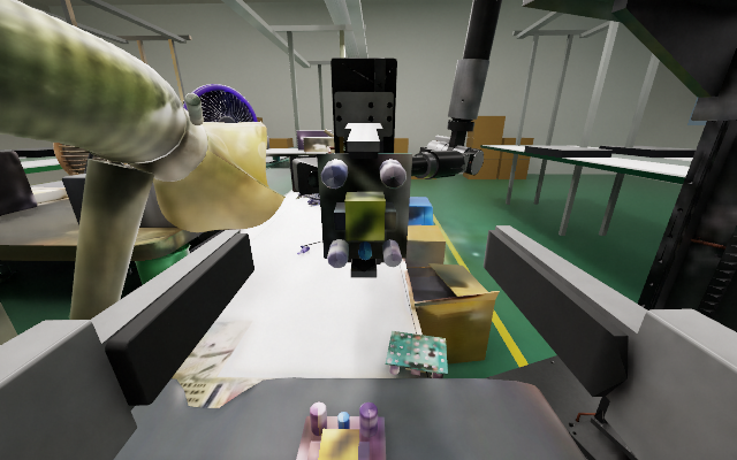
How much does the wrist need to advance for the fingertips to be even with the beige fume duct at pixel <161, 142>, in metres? 0.149 metres
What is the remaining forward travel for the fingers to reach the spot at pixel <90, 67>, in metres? 0.107 metres
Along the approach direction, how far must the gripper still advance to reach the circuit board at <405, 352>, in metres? 0.122 metres
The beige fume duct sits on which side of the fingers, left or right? left
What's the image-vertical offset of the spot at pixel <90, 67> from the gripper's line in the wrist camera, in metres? up by 0.066 metres
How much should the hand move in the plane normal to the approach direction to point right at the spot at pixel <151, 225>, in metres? left by 0.300 metres; down by 0.096 metres
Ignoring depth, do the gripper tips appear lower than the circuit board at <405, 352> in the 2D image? no
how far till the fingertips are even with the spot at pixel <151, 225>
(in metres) 0.294 metres
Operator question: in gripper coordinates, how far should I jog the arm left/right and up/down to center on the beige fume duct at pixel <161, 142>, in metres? left by 0.156 metres; up by 0.024 metres
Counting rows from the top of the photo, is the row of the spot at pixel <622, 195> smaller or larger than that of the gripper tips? smaller
